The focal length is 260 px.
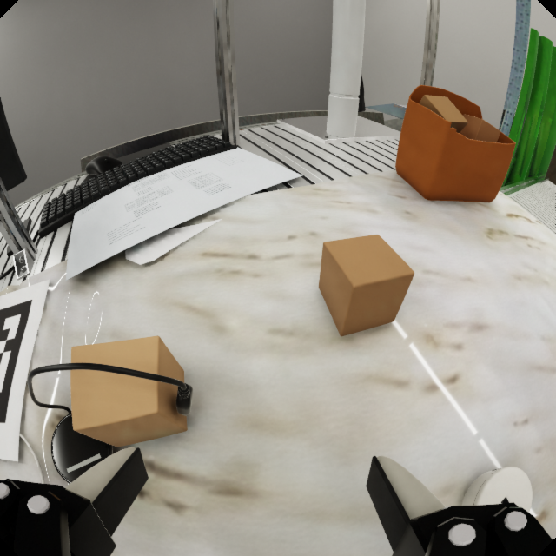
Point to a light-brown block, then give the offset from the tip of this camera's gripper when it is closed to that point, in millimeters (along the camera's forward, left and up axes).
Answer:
(373, 280), offset (86, -73, 68)

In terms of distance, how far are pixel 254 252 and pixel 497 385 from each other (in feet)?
0.914

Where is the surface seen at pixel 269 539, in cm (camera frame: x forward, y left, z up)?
(10.2, 0.5, -15.9)

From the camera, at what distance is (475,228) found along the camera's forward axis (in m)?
0.320

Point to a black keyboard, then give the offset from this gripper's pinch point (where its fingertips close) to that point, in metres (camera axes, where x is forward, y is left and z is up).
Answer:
(186, 151), offset (0.393, 0.181, 0.331)

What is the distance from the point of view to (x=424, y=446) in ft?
0.455

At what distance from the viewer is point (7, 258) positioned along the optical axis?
29.7 cm

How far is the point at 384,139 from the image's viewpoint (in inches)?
24.00

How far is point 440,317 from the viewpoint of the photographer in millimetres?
217

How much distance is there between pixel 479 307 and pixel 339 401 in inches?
7.46

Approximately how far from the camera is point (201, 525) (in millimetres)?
107

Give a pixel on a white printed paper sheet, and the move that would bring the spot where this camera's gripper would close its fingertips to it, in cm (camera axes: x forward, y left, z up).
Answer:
(129, 213), offset (23.5, 19.9, 16.0)

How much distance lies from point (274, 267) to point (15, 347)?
12.40 inches

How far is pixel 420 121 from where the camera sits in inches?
12.46

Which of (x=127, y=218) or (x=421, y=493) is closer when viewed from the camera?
(x=421, y=493)

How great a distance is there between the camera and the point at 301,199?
354 millimetres

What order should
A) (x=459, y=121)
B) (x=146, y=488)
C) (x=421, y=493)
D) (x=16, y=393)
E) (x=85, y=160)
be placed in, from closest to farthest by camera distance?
1. (x=421, y=493)
2. (x=146, y=488)
3. (x=16, y=393)
4. (x=459, y=121)
5. (x=85, y=160)

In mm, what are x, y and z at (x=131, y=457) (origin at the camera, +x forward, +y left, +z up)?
(65, 50, -62)

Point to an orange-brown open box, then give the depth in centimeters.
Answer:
(432, 135), 30.2 centimeters

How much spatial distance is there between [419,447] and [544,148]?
1.367m

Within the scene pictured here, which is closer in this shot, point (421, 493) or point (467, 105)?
point (421, 493)
